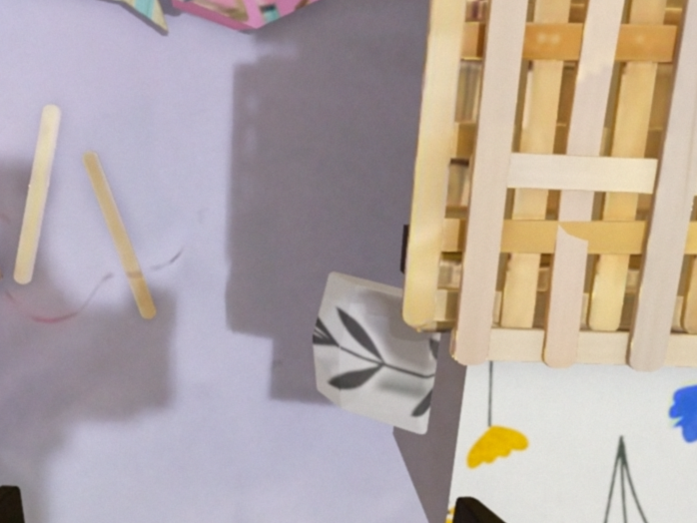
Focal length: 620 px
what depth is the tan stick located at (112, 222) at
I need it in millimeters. about 346mm
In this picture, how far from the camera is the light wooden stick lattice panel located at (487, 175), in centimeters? about 16.4cm
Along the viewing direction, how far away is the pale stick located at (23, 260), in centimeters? about 34.3cm
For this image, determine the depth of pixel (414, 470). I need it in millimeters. about 243mm
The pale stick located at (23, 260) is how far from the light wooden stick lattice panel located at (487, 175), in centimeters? about 28.8cm
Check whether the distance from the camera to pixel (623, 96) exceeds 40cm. no
